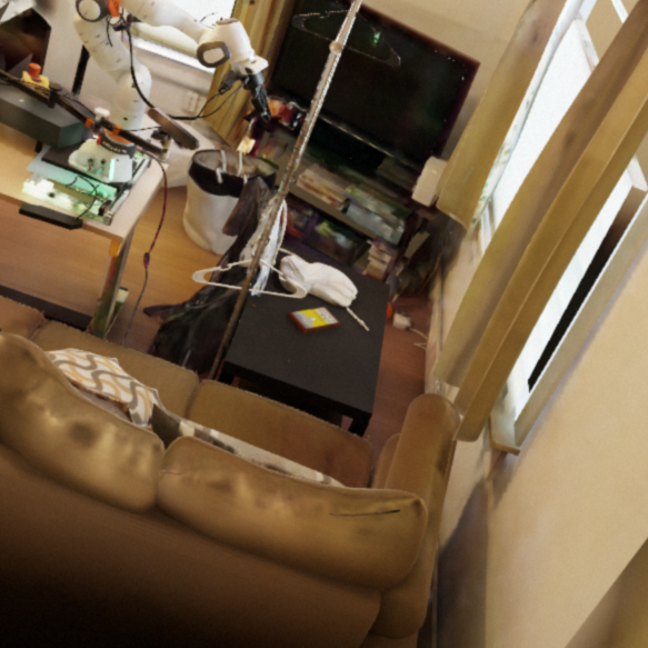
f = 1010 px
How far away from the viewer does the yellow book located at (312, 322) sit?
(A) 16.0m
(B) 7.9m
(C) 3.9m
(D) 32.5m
C
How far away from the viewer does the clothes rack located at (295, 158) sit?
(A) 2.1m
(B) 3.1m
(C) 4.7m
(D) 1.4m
B
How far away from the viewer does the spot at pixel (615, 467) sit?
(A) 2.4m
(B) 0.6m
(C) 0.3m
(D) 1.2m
A
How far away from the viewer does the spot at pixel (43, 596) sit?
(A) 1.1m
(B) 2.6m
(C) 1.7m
B
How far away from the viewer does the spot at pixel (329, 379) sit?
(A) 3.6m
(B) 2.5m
A
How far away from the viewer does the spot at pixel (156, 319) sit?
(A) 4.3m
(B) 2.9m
A
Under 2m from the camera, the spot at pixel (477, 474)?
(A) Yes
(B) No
B
